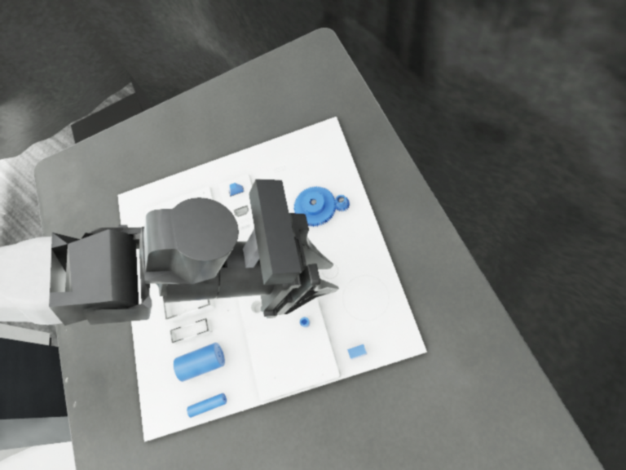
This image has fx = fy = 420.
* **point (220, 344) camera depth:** 22.9 in.
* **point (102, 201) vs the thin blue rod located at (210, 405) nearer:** The thin blue rod located at (210, 405).
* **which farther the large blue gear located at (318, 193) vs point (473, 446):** The large blue gear located at (318, 193).
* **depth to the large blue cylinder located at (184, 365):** 21.5 in.
